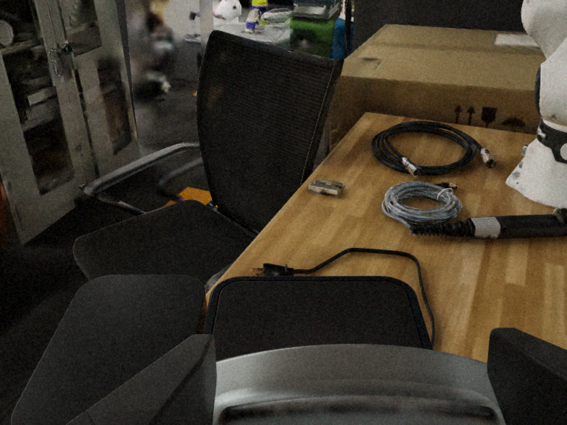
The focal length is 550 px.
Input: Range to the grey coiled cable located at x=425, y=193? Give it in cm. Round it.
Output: 103 cm
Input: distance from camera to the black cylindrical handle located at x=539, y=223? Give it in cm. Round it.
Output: 91 cm
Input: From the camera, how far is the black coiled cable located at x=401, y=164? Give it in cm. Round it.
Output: 116 cm
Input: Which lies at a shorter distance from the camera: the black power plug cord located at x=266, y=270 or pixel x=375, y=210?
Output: the black power plug cord located at x=266, y=270
